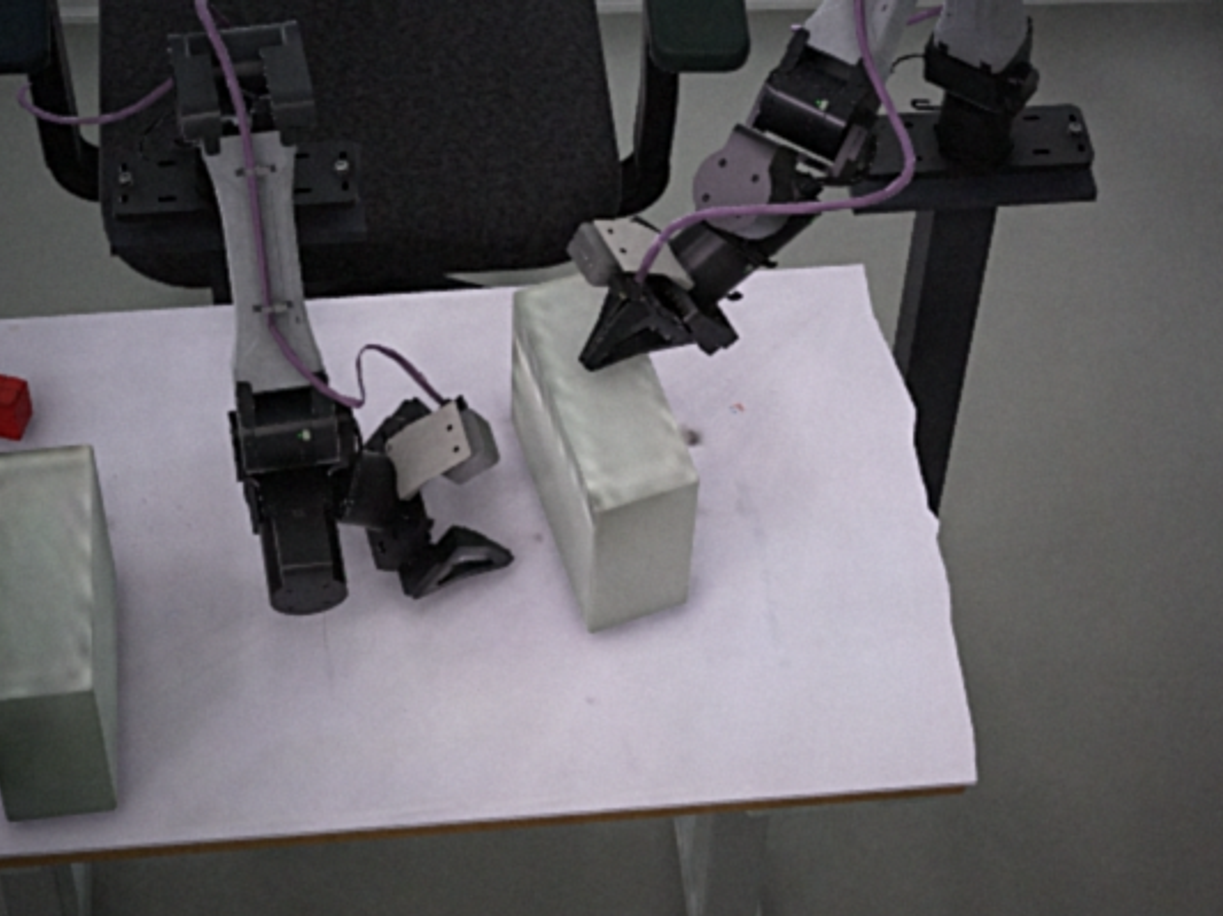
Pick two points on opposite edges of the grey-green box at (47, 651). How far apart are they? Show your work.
Physical span: about 25.9 cm
Endpoints: (47, 448), (47, 817)
Apparent span = 817 - 448 = 369 px
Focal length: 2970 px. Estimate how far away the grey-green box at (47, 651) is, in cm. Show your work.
Distance from the camera = focal length * physical span / apparent span = 2970 * 25.9 / 369 = 208.5 cm
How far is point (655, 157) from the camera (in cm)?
278.5
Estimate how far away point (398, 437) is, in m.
2.199
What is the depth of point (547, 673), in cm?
219.1
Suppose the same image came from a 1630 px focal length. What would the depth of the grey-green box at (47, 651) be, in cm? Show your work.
Distance from the camera = focal length * physical span / apparent span = 1630 * 25.9 / 369 = 114.4 cm
